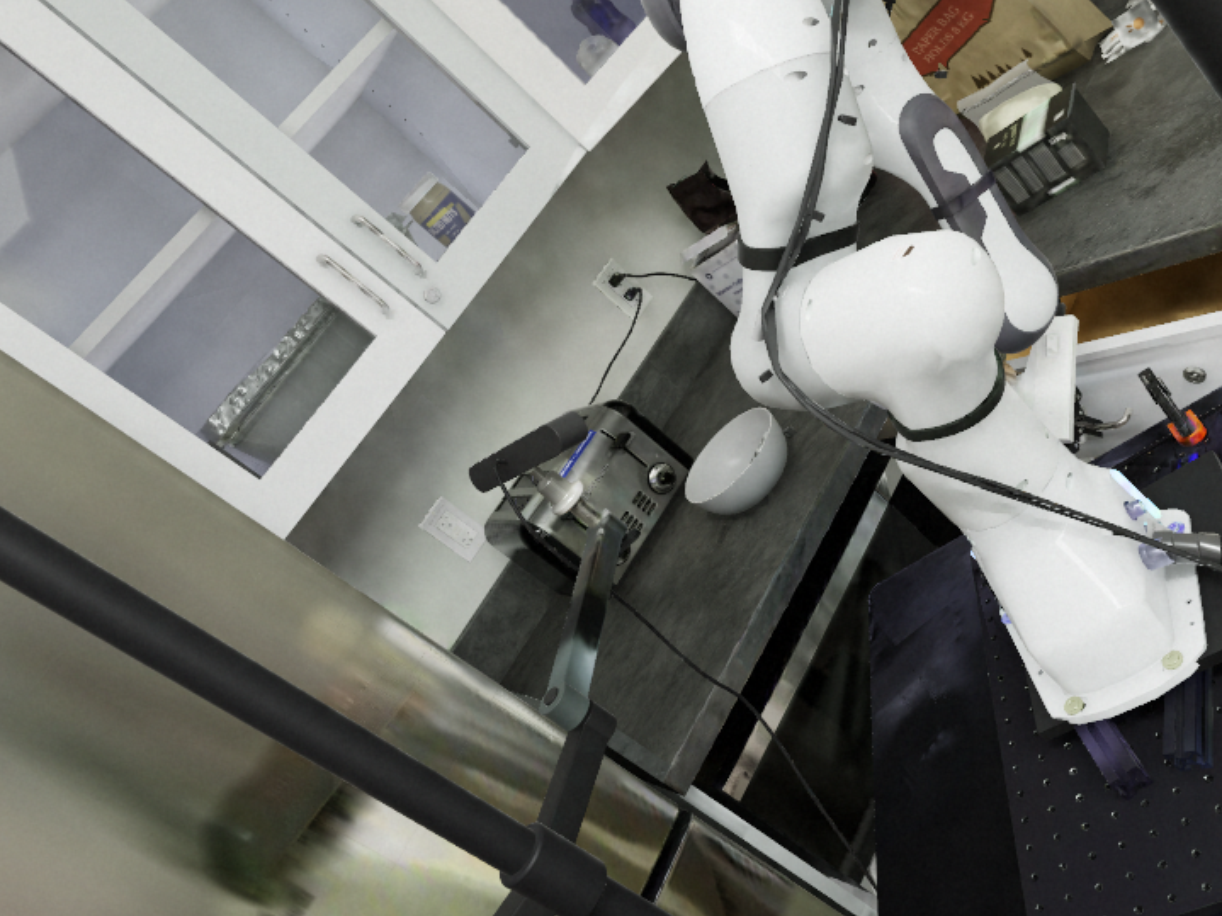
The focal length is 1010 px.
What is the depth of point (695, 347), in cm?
195.8
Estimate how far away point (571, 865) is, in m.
0.62
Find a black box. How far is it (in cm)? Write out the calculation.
Location: (1047, 162)
Edge pixels: (1024, 115), (1070, 186)
Span in the image = √((1070 − 1024)² + (186 − 115)²) = 85 px
Physical span ≈ 11.8 cm
Depth = focal length × physical span ÷ span in the image = 1010 × 11.8 ÷ 85 = 140.2 cm
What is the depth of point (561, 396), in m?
1.82
